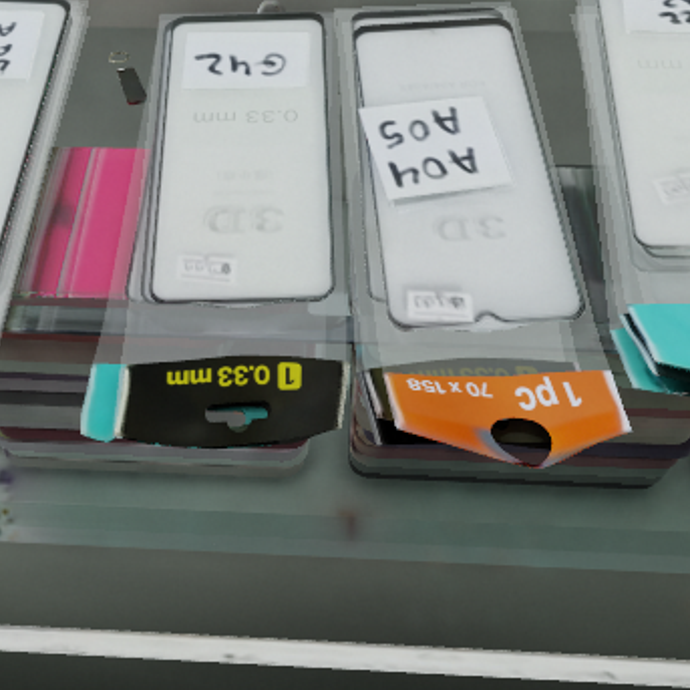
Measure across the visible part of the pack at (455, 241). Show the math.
True size ~ 8.2 cm
Edges: (368, 265), (566, 211)
Size in pixels = sqrt((566 - 368)**2 + (265 - 211)**2) = 205 px
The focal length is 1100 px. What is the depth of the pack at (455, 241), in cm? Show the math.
Distance from the camera = focal length * true size / size in pixels = 1100 * 8.2 / 205 = 44.0 cm
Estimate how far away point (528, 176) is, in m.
0.442
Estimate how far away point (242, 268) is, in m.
0.419
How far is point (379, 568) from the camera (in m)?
0.588
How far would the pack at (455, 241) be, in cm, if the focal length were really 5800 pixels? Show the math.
Distance from the camera = focal length * true size / size in pixels = 5800 * 8.2 / 205 = 232.0 cm
